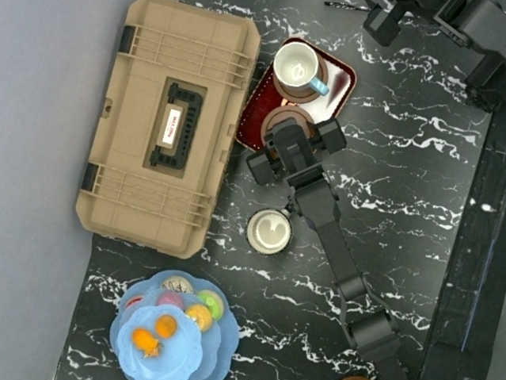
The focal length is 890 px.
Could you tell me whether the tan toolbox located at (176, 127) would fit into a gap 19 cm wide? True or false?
false
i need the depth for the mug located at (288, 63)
about 175 cm
